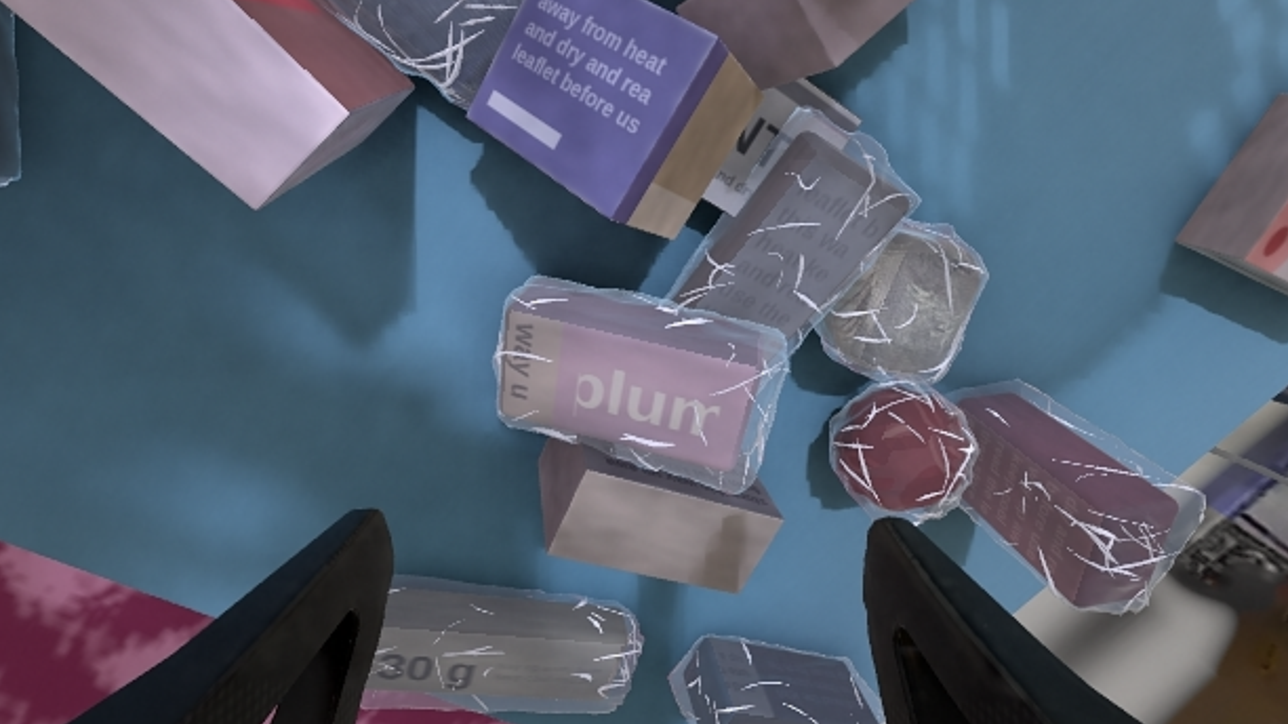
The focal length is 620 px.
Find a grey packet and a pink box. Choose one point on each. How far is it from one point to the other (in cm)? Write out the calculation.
Grey packet: at (844, 213), depth ~ 14.3 cm
Pink box: at (605, 358), depth ~ 14.5 cm
Offset in the image plane ~ 6.5 cm
Depth offset = 14.5 - 14.3 = 0.2 cm
Total distance = sqrt(offset in the image plane**2 + depth offset**2) = sqrt(6.5**2 + 0.2**2) = 6.5 cm
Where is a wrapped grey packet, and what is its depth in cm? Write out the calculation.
Location: (491, 645)
Opposite edges: (500, 711), (505, 587)
Size in pixels = sqrt((505 - 500)**2 + (711 - 587)**2) = 124 px
Physical size ~ 4.1 cm
Depth = focal length * physical size / size in pixels = 620 * 4.1 / 124 = 20.5 cm
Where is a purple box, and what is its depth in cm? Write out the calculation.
Location: (592, 74)
Opposite edges: (500, 46), (725, 158)
Size in pixels = sqrt((725 - 500)**2 + (158 - 46)**2) = 251 px
Physical size ~ 5.1 cm
Depth = focal length * physical size / size in pixels = 620 * 5.1 / 251 = 12.6 cm
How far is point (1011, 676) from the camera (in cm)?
6.5
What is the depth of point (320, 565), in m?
0.08
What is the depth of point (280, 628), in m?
0.07
